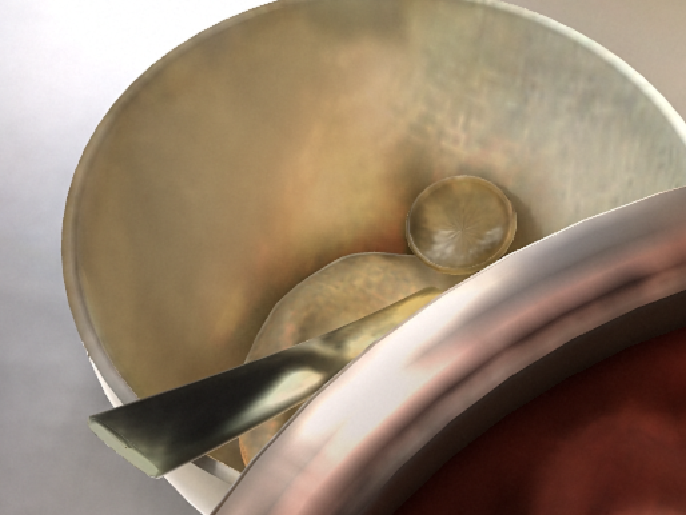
**Question:** Estimate how far the spot at pixel x=349, y=244 lies from the spot at pixel x=559, y=122 in the physical scene. Answer in centimetres. A rough figure will do. Just the number.
**Answer:** 5

**Question:** Depth order question: does the spot at pixel x=349, y=244 come after the spot at pixel x=545, y=282 going away from the camera?
**Answer:** yes

**Question:** From this vantage point, how far off is the spot at pixel x=557, y=258, in centimetres? A rough figure will do. Just the number.
**Answer:** 30

**Question:** How far is the spot at pixel x=559, y=122 from me, looking through this camera, in centimetres? A rough figure will do. Just the number.
**Answer:** 41

